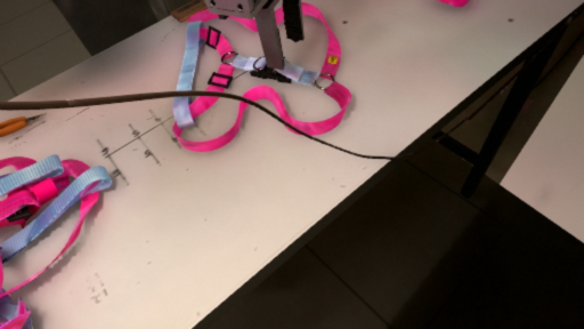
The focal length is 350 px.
Tell me the distance between the camera and pixel (317,240).
111.1 cm.
depth from camera for the small orange handled scissors at (7,128)
45.3 cm.
Can you tell how far the dark brown cable at (42,104) is from the camera?
10.3 cm.
Which one is farther, camera-wise: pixel (395,280) or pixel (31,320)?
Pixel (395,280).
Depth estimate for pixel (13,241), please.
35.0 cm.
